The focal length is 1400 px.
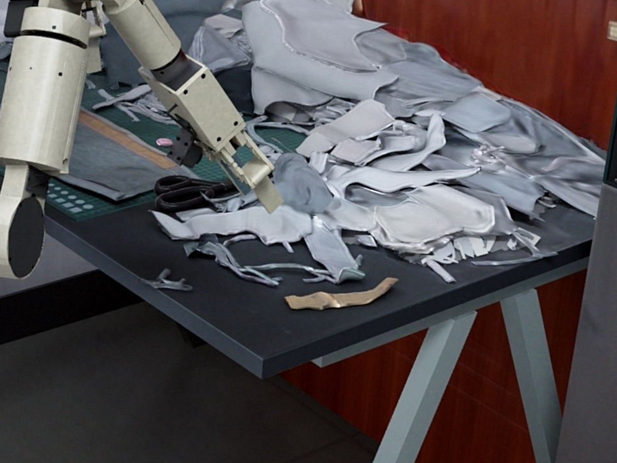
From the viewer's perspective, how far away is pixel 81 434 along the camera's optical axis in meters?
2.690

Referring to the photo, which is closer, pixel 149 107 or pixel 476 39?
pixel 149 107

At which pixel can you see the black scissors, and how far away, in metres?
[175,190], 1.831 metres

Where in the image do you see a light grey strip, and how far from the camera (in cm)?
[141, 88], 217.8 cm

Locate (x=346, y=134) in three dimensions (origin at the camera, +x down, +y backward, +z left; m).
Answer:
(-0.133, -1.919, -0.052)

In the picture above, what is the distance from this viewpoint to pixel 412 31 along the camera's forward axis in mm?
2390

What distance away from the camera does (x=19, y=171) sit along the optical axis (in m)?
1.237

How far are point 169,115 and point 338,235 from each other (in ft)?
1.426

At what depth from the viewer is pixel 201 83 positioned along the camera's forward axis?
4.338 feet

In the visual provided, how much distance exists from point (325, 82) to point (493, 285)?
23.01 inches

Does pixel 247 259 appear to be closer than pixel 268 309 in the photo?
No

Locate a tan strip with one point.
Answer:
[363, 297]

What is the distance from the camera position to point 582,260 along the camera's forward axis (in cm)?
185.1

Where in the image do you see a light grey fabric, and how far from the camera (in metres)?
(312, 67), 2.166 metres

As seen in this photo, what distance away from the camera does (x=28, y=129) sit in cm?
123.2

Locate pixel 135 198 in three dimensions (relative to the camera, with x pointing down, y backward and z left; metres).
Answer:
(-0.043, -1.833, 0.227)

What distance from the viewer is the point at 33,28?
1.252m

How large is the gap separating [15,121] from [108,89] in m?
0.986

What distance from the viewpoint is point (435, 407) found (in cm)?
174.3

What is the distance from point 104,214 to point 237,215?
17.2 centimetres

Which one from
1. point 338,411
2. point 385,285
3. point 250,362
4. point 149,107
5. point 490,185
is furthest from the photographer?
point 338,411
